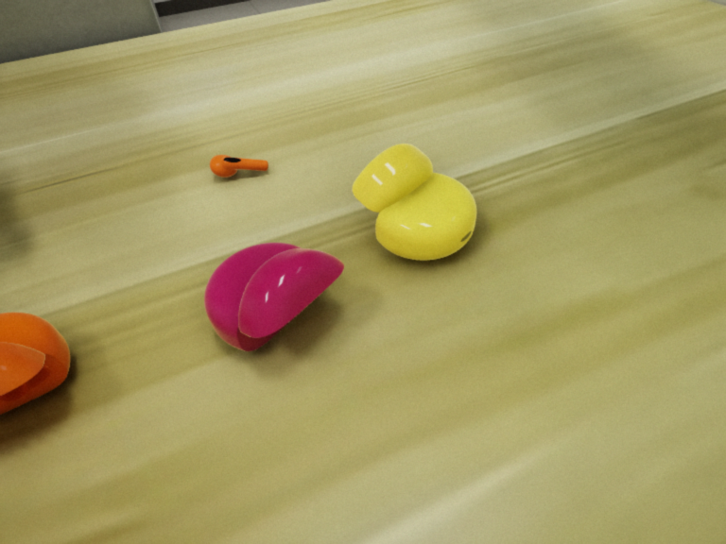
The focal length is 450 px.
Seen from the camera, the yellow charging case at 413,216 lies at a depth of 196 millimeters.
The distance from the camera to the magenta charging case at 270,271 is 155 millimeters.
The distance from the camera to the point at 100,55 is 420 millimeters.
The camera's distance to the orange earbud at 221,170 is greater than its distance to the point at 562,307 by 71 millimeters.
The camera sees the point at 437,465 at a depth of 146 millimeters.
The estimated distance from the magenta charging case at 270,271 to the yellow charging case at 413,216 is 71 millimeters.
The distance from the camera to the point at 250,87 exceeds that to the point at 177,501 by 210 millimeters.
